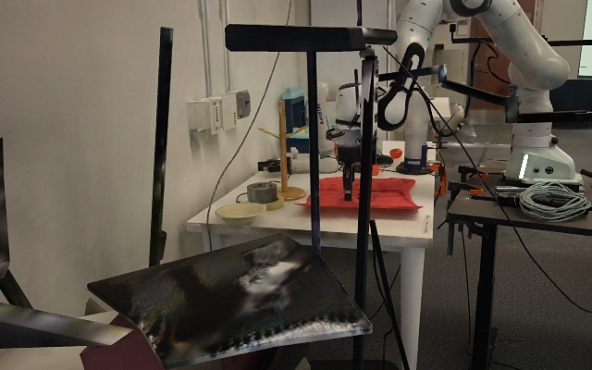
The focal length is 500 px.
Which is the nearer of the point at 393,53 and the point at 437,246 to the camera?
the point at 393,53

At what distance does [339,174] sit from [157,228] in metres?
1.166

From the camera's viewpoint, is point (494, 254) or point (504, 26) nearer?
point (504, 26)

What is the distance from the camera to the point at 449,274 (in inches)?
112.08

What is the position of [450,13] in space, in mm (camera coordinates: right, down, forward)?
(447, -498, 1448)

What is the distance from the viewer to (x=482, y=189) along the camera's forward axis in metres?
1.605

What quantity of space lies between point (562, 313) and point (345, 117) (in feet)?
5.519

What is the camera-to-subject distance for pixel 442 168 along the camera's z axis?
6.854 feet

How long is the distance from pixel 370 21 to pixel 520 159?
60.55 inches

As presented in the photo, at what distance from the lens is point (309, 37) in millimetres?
785

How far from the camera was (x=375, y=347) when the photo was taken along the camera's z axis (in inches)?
85.39

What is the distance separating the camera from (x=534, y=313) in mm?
2406

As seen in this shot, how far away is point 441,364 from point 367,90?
55.99 inches

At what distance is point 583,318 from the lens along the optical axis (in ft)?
7.688

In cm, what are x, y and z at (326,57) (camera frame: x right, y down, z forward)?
(17.7, -75.0, 294.3)

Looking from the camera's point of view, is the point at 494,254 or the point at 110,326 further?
the point at 494,254

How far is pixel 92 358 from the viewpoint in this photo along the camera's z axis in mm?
726
